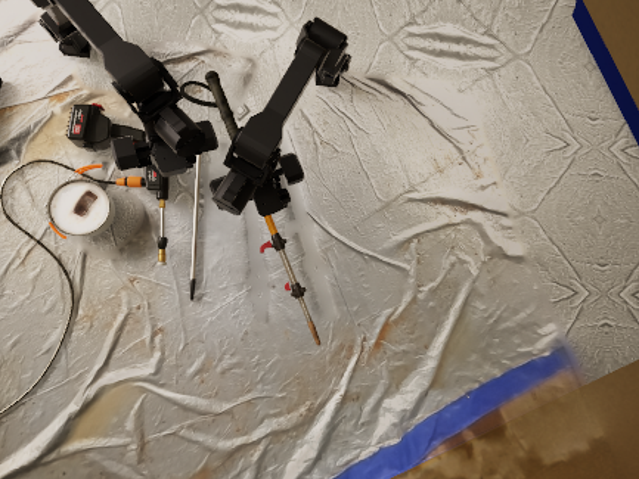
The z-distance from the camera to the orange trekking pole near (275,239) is 96.7 centimetres.
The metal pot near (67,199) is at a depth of 99.3 centimetres.
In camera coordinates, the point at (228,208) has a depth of 78.9 centimetres.
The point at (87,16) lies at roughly 67.0 centimetres from the camera.
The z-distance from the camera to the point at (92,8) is 67.2 centimetres.
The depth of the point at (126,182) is 103.7 centimetres.
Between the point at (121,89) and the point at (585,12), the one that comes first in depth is the point at (121,89).
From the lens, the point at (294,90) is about 73.2 centimetres away.
